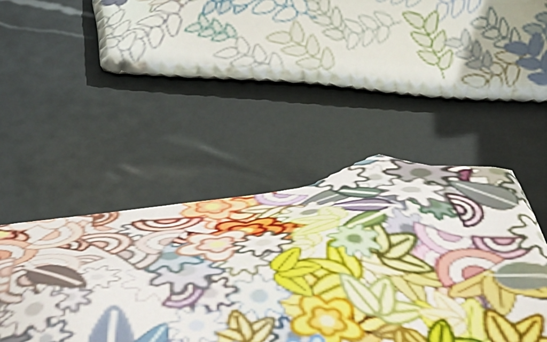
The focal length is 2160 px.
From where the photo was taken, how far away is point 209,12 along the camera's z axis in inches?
38.52

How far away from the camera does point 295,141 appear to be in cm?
94.1

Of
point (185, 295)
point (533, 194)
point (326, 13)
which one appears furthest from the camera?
point (326, 13)

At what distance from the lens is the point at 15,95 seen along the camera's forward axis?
0.97 m

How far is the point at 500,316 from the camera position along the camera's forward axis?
77.5cm

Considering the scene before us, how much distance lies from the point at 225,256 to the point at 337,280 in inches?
1.69

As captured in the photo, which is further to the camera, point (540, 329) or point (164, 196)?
point (164, 196)

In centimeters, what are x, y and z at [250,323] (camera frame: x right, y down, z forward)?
(-0.8, 5.2, 74.3)

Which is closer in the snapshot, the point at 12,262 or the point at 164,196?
the point at 12,262

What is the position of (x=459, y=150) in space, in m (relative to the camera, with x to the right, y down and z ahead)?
(0.080, -0.009, 0.935)

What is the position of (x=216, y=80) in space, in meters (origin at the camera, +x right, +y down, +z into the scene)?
(-0.026, -0.041, 0.974)

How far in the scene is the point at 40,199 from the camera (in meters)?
0.92

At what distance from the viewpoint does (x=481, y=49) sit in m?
0.96

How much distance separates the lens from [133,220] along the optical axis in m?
0.82

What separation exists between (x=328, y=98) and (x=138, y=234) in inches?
7.28

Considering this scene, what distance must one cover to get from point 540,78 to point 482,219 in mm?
152

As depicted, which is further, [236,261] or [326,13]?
[326,13]

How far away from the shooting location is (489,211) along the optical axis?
0.82 m

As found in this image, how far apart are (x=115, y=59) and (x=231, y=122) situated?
6.2 centimetres

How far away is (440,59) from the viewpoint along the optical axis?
960 mm

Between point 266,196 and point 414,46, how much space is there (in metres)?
0.16

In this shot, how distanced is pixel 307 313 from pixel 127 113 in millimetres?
235

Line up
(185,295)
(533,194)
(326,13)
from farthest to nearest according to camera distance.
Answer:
1. (326,13)
2. (533,194)
3. (185,295)
